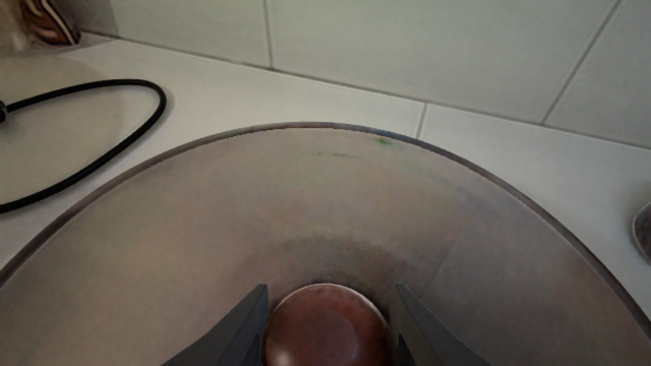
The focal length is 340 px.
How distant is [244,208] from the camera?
167mm

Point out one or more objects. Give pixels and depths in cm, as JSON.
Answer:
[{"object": "black power cord", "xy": [53, 188], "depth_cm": 30.3}, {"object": "brown food packet", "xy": [35, 14], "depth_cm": 44.1}]

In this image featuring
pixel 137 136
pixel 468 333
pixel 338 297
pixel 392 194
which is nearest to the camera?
pixel 338 297

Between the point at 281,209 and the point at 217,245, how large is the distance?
34 mm

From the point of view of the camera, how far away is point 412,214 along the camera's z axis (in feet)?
0.559

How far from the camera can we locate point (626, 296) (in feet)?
0.583

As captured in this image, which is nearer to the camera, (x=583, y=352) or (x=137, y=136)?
(x=583, y=352)

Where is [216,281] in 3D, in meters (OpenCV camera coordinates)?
(-0.045, 0.040, 0.140)

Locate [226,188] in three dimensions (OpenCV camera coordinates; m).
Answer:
(-0.052, 0.003, 0.178)

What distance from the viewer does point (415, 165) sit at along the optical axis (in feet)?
0.664

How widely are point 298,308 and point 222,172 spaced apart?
0.106 metres

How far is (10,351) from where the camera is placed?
131mm

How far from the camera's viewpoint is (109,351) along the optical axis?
125mm

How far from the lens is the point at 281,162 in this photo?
0.193 meters

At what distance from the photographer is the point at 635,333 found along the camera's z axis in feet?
0.505

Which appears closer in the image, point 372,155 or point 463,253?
point 463,253

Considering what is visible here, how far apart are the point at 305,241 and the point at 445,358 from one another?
0.092 metres

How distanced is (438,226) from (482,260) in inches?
0.97
